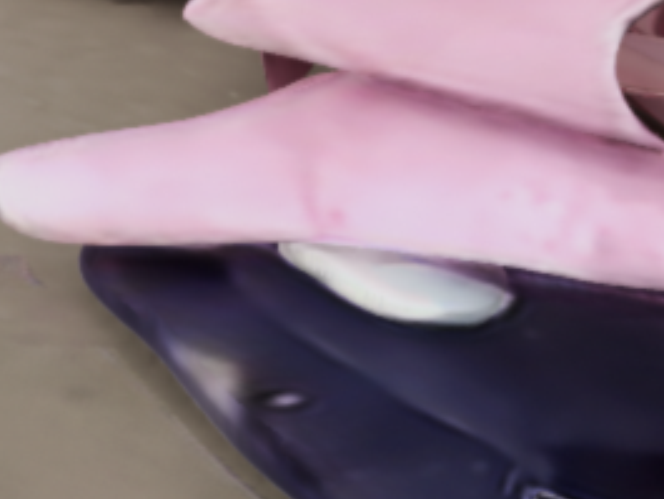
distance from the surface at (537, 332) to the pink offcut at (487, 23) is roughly 8.9 cm
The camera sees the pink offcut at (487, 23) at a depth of 54.2 cm.
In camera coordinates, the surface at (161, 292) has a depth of 60.3 cm.
